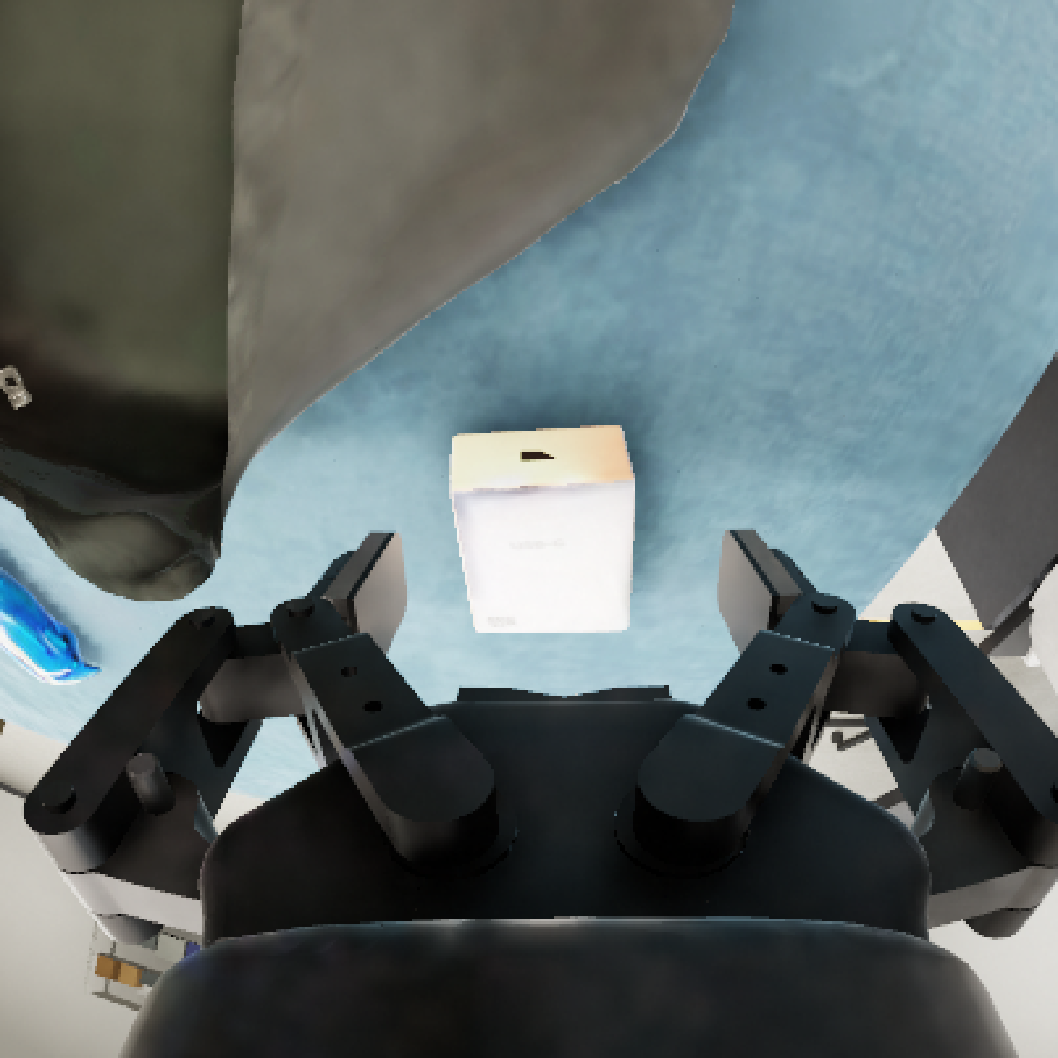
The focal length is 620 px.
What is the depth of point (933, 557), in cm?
143.4
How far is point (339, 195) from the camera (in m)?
0.12
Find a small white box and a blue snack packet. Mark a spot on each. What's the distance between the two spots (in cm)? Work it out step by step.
Small white box: pixel (510, 523), depth ≈ 18.0 cm
Blue snack packet: pixel (19, 628), depth ≈ 23.9 cm
Difference across the image ≈ 28.7 cm
Depth difference = 23.9 - 18.0 = 5.9 cm
Distance = √(difference across the image² + depth difference²) = √(28.7² + 5.9²) = 29.3 cm
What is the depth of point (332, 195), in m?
0.12
